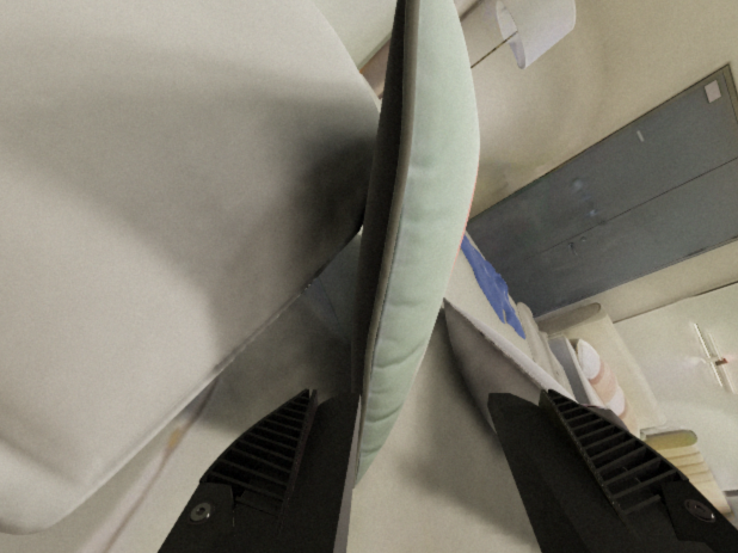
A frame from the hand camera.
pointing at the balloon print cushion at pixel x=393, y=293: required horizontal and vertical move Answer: 12 mm left; 23 mm up.
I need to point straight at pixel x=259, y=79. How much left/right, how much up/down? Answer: 107 mm left; 161 mm up.
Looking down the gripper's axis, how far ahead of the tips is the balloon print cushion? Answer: 66 mm.
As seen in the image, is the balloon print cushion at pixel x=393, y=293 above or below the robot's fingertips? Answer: Above.
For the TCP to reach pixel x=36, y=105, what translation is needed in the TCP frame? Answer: 163 mm left; 120 mm up; 27 mm forward.
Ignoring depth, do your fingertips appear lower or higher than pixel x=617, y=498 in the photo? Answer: Higher.
